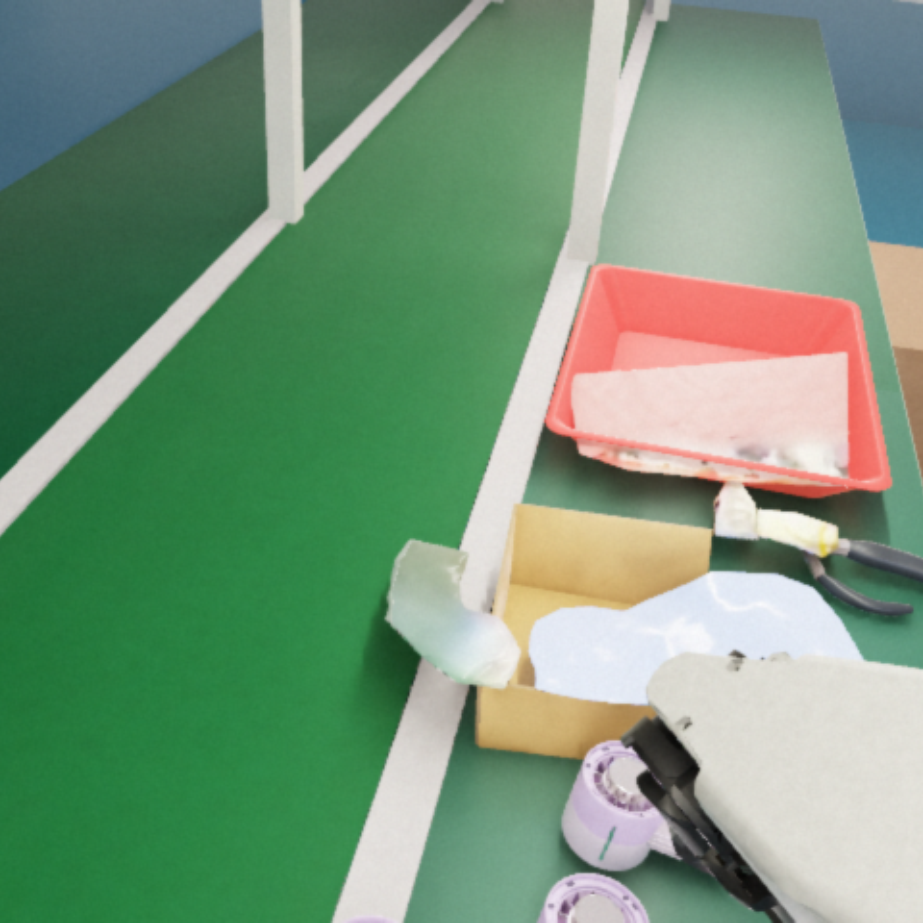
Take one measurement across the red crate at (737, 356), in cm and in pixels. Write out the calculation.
True size ≈ 33.4 cm
Edges: (563, 357), (876, 406)
Size in the image = √((876 - 563)² + (406 - 357)²) = 317 px
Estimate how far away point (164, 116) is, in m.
2.130
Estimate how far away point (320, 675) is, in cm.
93.1
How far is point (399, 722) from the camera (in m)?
0.896
